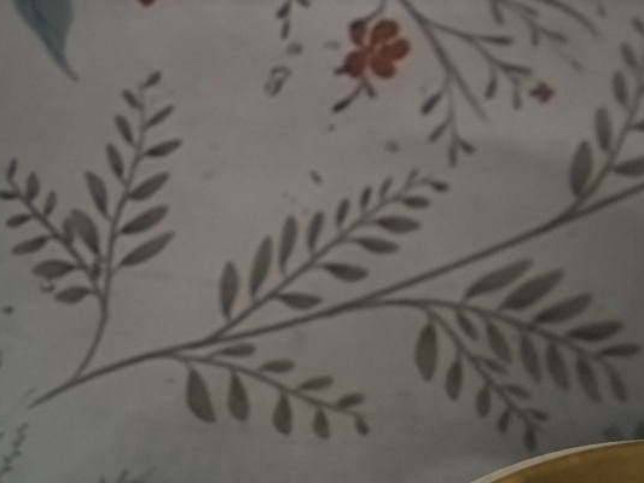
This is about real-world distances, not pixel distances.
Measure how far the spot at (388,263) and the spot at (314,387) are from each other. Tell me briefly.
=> Somewhere around 2.6 centimetres.
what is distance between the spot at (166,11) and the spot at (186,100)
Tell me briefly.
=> approx 2.0 centimetres
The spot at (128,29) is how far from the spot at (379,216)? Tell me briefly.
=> Close to 6.4 centimetres.
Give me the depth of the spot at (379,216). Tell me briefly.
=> About 15.9 centimetres.
